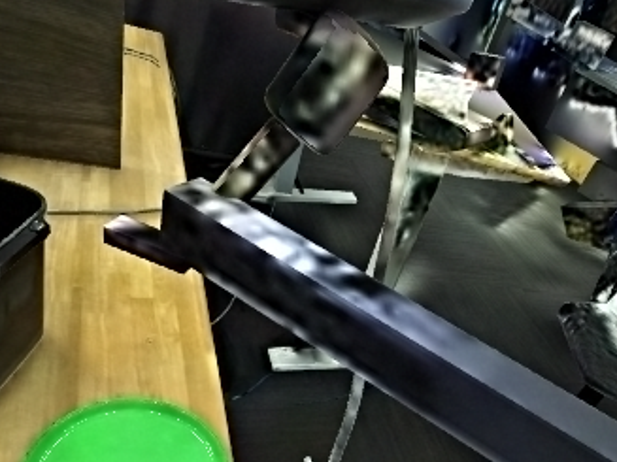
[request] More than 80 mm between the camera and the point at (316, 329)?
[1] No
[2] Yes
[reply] 2
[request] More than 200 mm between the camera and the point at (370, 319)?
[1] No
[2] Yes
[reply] 1
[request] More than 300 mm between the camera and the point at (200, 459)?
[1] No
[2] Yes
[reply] 2
